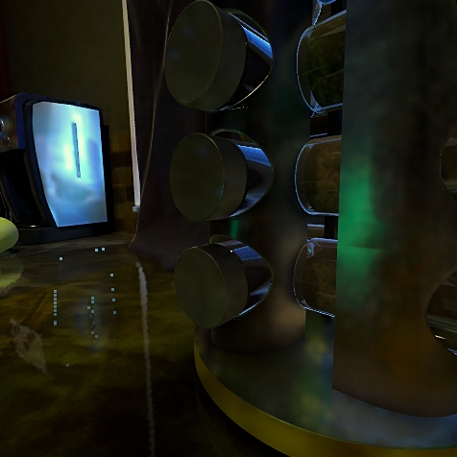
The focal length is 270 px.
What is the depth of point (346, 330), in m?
0.12
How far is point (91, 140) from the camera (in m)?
0.73
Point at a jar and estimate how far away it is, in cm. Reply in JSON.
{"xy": [206, 34], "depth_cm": 11.5}
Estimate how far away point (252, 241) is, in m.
0.14
